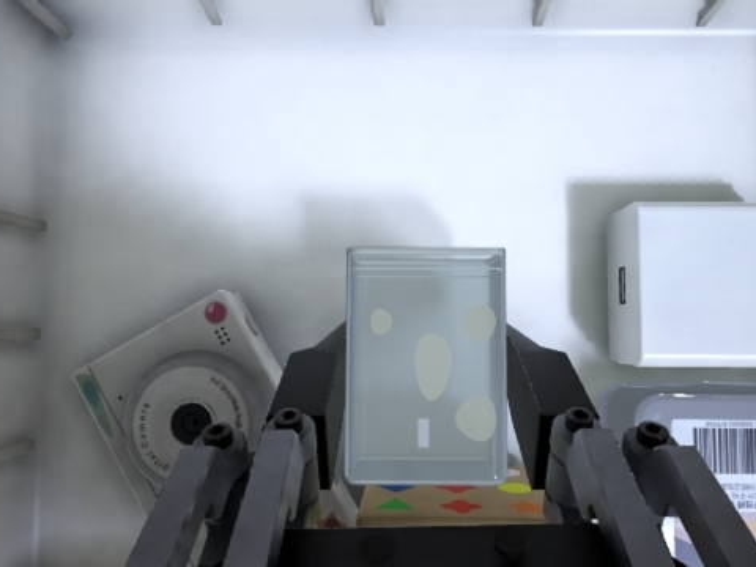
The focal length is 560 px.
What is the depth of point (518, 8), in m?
0.201
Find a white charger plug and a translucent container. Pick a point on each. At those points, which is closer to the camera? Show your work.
White charger plug: at (748, 298), depth: about 17.3 cm
Translucent container: at (400, 415), depth: about 15.1 cm
Comparison: 15.1 < 17.3
Answer: translucent container
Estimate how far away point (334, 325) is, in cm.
20.2
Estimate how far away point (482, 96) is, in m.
0.208
